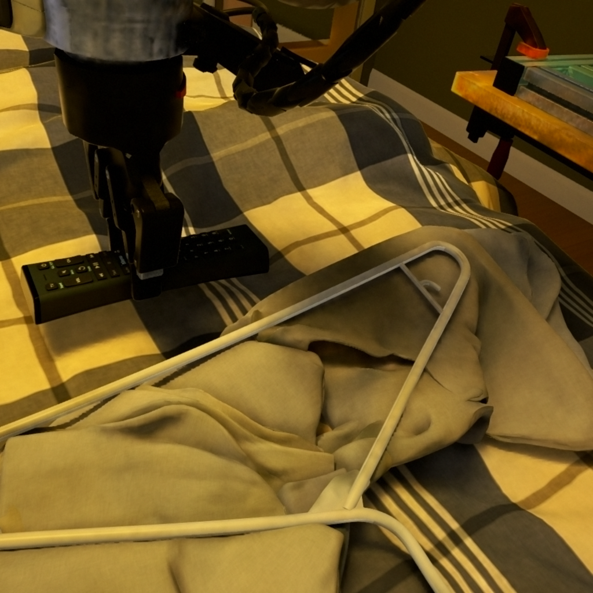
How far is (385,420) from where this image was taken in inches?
14.02

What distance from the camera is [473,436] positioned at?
38.3 centimetres

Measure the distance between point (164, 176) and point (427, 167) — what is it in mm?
313

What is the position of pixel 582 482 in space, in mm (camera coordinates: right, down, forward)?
(201, 130, 396)

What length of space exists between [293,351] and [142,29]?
0.20 meters

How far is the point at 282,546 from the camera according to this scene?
0.955 feet

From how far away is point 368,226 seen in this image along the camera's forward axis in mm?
596

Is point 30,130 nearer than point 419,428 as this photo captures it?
No

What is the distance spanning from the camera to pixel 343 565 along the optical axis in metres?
0.30

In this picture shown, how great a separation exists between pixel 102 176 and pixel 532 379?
13.48 inches

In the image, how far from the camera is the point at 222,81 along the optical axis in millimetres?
768

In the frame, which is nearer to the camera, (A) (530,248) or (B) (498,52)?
(A) (530,248)

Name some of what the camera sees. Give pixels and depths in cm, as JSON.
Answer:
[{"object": "white clothes hanger", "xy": [336, 505], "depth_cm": 31.3}, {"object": "remote", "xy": [55, 280], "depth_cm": 40.6}]

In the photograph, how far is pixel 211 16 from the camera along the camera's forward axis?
0.38 metres

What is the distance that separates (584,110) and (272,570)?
62.4 centimetres

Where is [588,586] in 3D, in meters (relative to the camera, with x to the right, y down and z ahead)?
(0.171, 0.170, 0.329)

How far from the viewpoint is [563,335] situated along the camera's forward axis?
0.48 m
